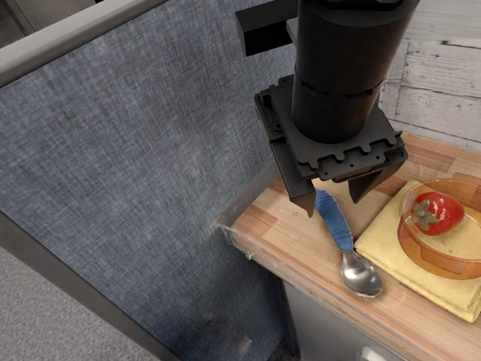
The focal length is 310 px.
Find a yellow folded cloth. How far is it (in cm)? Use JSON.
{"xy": [462, 292], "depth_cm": 25.2}
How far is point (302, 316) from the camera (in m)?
0.448
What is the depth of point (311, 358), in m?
0.587
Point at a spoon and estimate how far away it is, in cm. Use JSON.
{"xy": [356, 281], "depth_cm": 28.8}
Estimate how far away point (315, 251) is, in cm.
32.0
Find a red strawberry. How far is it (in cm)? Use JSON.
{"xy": [441, 213], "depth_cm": 26.8}
